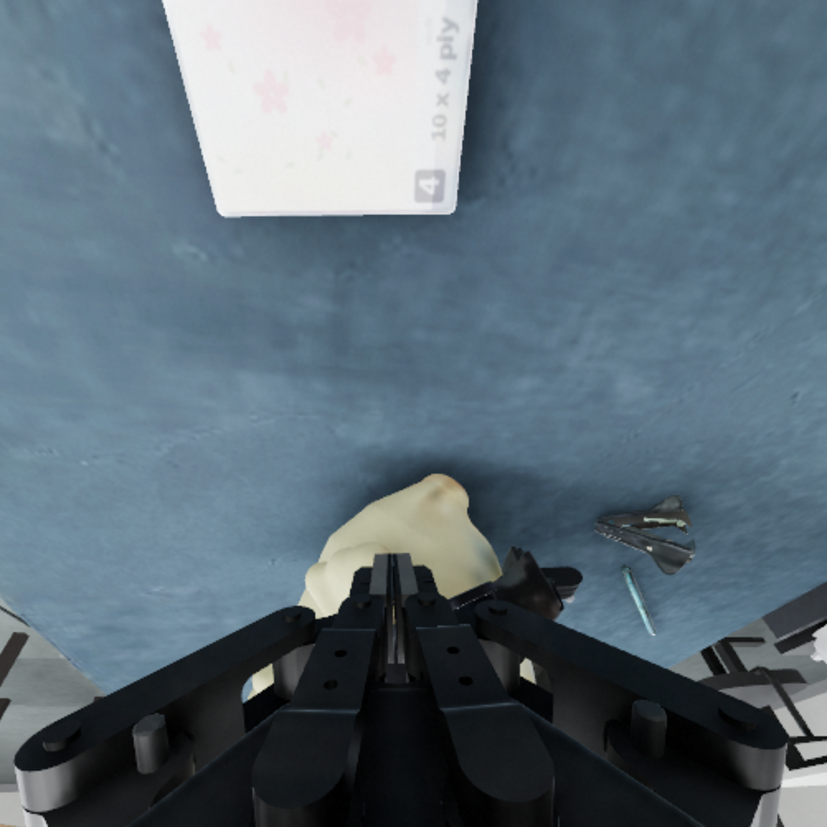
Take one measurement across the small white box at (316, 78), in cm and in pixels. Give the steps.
True size ~ 7.1 cm
Edges: (183, 78), (468, 78)
Size in the image = 468 - 183 = 285 px
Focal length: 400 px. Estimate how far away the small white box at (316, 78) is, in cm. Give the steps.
Distance = focal length * true size / size in the image = 400 * 7.1 / 285 = 10.0 cm
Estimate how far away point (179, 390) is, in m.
0.19
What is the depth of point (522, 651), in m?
0.09
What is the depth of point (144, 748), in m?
0.07
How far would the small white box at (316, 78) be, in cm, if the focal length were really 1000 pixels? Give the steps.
Distance = focal length * true size / size in the image = 1000 * 7.1 / 285 = 24.9 cm
